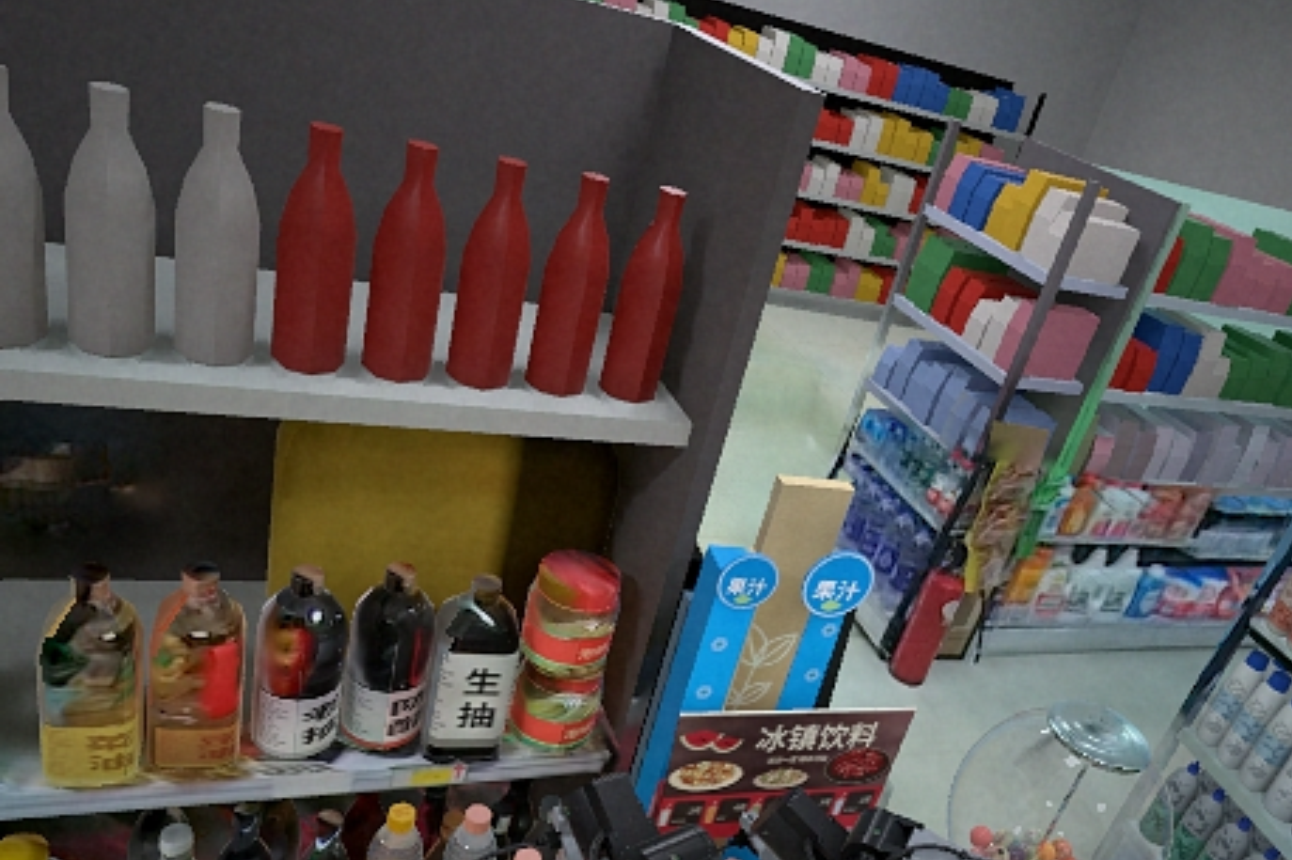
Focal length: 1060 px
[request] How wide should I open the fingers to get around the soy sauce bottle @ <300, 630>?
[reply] roughly 9.5 centimeters
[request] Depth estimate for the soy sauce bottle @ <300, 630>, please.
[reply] roughly 115.8 centimeters
